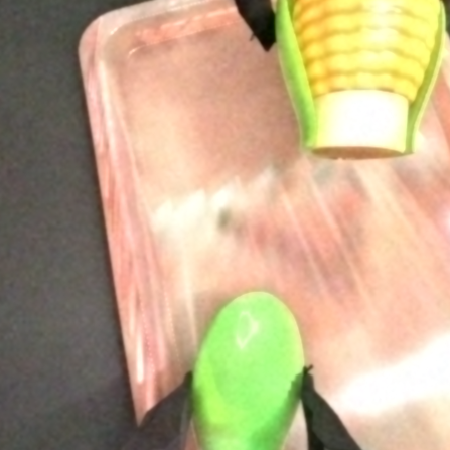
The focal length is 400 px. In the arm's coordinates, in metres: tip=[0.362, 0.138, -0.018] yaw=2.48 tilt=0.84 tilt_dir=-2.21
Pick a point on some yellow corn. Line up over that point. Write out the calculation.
Yellow corn: at (338, 71)
Spot straight below the gripper: (249, 366)
Error right in the image ≈ 0.025 m
Error up in the image ≈ 0.074 m
Image right, in the arm's axes = (cos(yaw), sin(yaw)) = (cos(2.48), sin(2.48)) = (-0.789, 0.614)
Image up, in the arm's axes = (-sin(yaw), cos(yaw)) = (-0.614, -0.789)
Move = error right × image right + error up × image up = 0.025 × (-0.789, 0.614) + 0.074 × (-0.614, -0.789) = (-0.065, -0.043) m
Target = tip + move = (0.362, 0.138) + (-0.065, -0.043) = (0.297, 0.095) m
Length of the move = √((-0.065)² + (-0.043)²) = 0.078 m
Lined up to begin with (within 0.02 m)? 0.078 ≥ 0.02, so no
